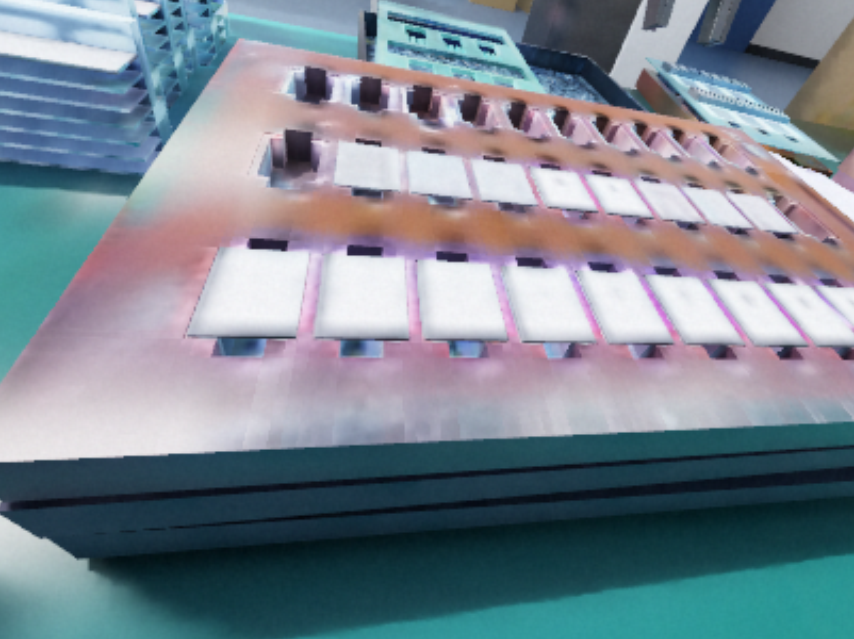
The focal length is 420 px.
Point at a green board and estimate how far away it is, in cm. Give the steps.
Pixel: (435, 37)
Opposite edges: (377, 31), (523, 57)
Apparent span = √((523 - 377)² + (57 - 31)²) = 148 px
Real span ≈ 11.4 cm
Distance = focal length · real span / apparent span = 420 · 11.4 / 148 = 32.4 cm
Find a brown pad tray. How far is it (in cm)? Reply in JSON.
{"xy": [167, 410], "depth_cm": 7.3}
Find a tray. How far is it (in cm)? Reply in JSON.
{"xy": [486, 486], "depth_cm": 9.9}
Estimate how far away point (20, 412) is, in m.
0.07
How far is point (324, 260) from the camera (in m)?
0.10
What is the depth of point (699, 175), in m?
0.20
